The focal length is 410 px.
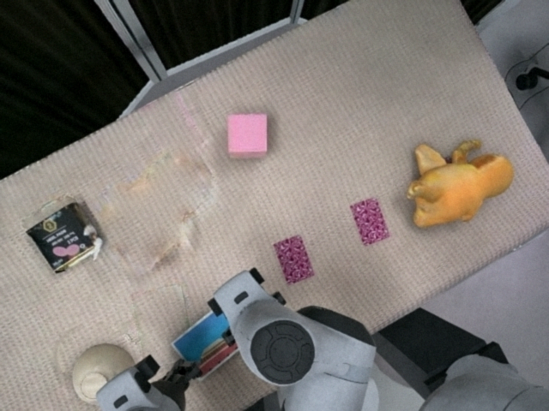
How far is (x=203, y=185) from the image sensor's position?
0.808 meters

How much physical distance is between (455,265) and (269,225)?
0.393 meters

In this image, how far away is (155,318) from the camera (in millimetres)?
794

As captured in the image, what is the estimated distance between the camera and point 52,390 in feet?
2.545

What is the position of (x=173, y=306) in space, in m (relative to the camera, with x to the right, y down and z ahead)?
(-0.196, 0.198, 0.798)

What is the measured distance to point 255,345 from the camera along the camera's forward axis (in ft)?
1.509

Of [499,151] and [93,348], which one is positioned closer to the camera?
[93,348]

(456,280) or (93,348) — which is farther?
(456,280)

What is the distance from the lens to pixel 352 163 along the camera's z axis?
83.3 centimetres

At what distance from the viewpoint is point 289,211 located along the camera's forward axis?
0.820 metres

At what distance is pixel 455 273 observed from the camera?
84.5 centimetres

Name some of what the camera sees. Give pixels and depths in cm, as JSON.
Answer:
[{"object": "pink patterned card", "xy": [371, 232], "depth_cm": 83.1}, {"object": "black package", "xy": [69, 230], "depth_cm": 74.2}, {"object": "pink cube", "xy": [240, 141], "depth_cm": 74.3}, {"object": "yellow plush toy", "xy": [456, 189], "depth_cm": 74.8}]

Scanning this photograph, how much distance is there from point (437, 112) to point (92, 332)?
0.816 meters

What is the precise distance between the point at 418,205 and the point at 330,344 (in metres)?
0.414

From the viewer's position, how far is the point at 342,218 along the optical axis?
82.9 centimetres

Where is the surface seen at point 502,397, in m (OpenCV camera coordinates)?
(0.169, 0.143, 0.305)

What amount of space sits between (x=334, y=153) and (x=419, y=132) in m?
0.184
